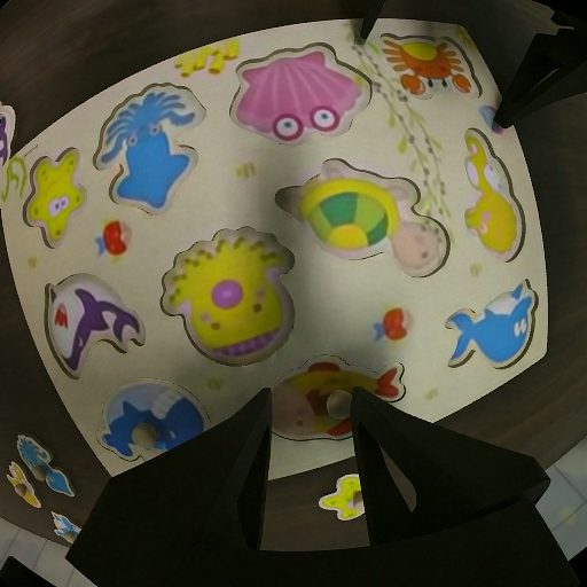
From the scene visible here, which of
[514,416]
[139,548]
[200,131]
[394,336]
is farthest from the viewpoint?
[514,416]

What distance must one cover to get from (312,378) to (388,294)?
5.1 cm

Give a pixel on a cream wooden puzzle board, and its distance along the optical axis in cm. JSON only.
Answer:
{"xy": [402, 182], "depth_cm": 11.4}

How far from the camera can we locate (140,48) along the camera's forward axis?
9.3cm

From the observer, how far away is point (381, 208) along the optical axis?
11.6 centimetres

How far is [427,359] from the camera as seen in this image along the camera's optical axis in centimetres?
12.6

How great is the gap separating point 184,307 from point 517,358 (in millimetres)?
194

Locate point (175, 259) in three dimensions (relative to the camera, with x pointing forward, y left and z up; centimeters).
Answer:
(11.2, 5.0, 1.4)

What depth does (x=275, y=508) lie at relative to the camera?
5.68 inches

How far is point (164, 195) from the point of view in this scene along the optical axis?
0.108 m

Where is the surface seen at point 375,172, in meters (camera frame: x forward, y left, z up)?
(0.109, -0.035, 0.052)

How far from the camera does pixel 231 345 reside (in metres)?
0.121

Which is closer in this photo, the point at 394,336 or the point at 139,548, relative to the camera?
the point at 139,548

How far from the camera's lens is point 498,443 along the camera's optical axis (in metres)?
0.151

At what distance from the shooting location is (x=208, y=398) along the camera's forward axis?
0.121 meters

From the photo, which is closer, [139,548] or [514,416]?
[139,548]

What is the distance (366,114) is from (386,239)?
0.190 feet

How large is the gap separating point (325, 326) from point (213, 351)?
51 mm
